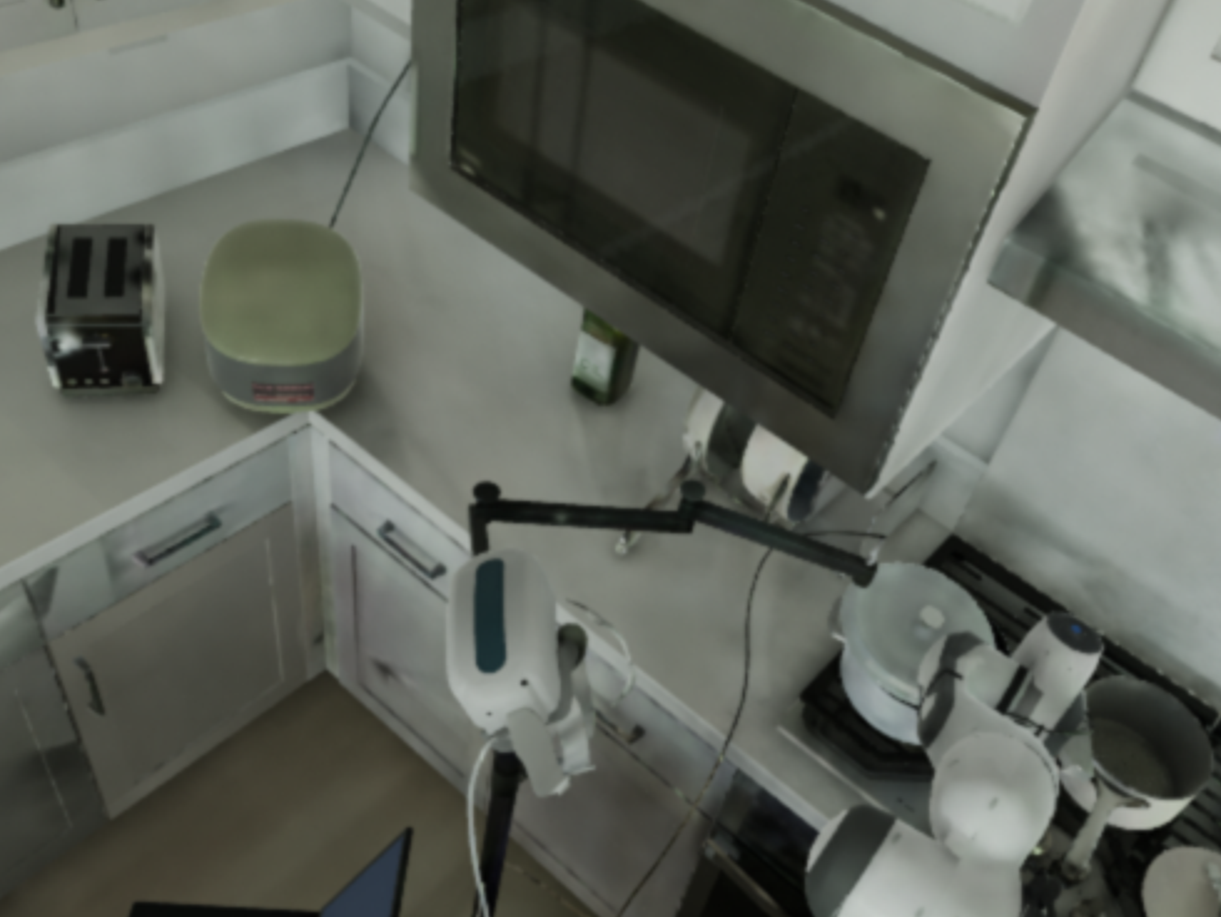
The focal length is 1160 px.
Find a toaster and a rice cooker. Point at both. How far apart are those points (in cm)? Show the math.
Toaster: pixel (123, 340), depth: about 181.3 cm
Rice cooker: pixel (292, 305), depth: about 185.4 cm
Gap in the image plane: about 25.8 cm
Depth gap = 185.4 - 181.3 = 4.1 cm
Distance = sqrt(gap in the image plane^2 + depth gap^2) = sqrt(25.8^2 + 4.1^2) = 26.1 cm
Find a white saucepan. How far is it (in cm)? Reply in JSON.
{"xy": [1162, 711], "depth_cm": 169.7}
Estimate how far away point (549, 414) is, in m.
2.055
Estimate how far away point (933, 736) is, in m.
1.155
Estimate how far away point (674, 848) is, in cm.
195.8
